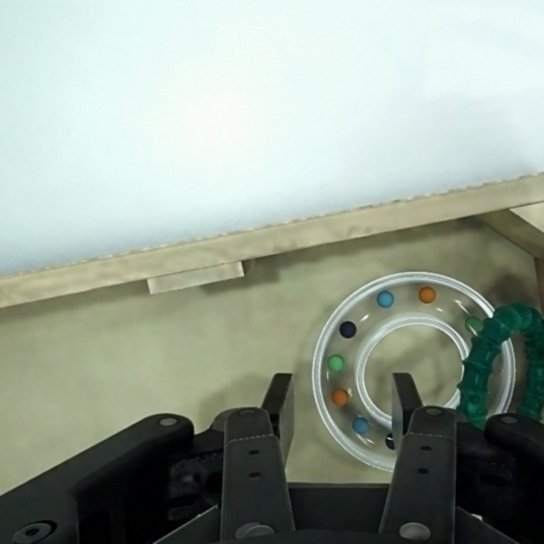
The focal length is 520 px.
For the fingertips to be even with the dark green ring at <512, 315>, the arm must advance 0.017 m.
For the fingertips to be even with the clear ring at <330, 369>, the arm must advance 0.019 m.
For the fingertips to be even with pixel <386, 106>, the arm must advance 0.043 m.
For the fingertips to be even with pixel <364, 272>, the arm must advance 0.041 m.
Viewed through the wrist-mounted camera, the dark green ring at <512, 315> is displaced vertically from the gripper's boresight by 0.031 m up.
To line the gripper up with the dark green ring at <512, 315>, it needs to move 0.064 m right.
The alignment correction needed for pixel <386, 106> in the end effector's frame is 0.017 m right and 0.114 m up.
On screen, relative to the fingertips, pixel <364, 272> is higher.
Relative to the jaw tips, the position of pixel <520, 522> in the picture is lower.
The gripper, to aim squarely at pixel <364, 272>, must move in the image up.
